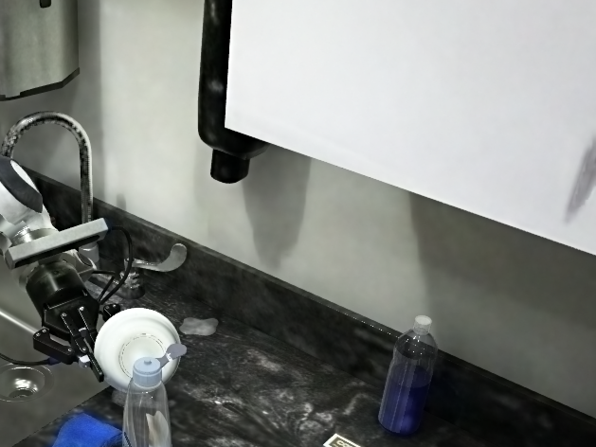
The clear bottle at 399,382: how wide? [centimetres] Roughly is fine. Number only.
6
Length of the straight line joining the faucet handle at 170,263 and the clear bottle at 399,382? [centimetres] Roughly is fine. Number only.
46
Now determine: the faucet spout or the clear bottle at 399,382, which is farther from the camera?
faucet spout
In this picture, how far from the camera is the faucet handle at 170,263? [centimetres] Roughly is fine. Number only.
138
